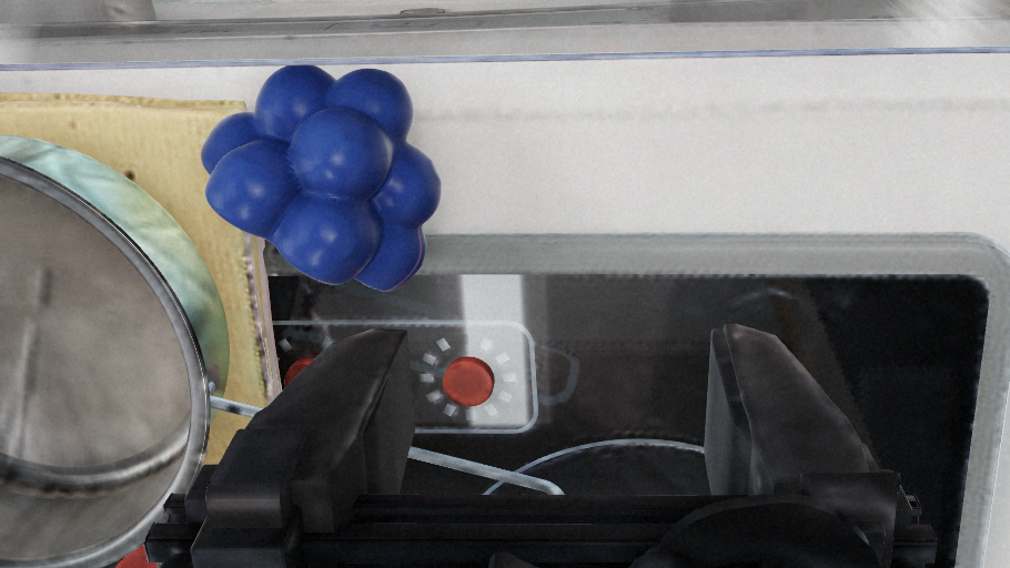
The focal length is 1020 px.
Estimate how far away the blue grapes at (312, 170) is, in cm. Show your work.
Actual size ≈ 4.6 cm
Opposite edges: (201, 156), (441, 188)
Size in pixels = √((441 − 201)² + (188 − 156)²) = 242 px
Distance from the camera = focal length × actual size / size in pixels = 1020 × 4.6 / 242 = 19.4 cm
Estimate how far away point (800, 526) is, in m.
0.117
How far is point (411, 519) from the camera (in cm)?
13.6
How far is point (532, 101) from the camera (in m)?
0.215
